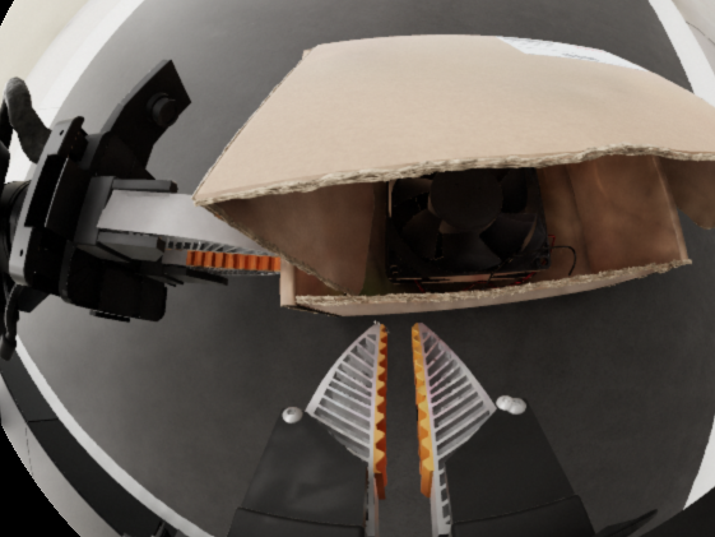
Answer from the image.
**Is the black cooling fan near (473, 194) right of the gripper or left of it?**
I'm going with right.

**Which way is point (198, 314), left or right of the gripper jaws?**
left

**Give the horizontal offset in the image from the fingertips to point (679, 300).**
My estimate is 22.2 cm to the right.

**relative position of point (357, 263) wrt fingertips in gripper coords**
1.8 cm to the left, 1.4 cm up and 3.5 cm forward to get there.

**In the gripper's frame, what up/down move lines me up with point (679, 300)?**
The TCP, moving up or down in the gripper frame to center on point (679, 300), needs to go 4.2 cm down.

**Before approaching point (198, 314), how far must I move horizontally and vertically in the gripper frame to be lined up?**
To center point (198, 314) on the tool axis, the gripper moves 14.1 cm to the left and 4.6 cm down.

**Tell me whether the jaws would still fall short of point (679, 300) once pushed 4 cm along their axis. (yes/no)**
Yes.

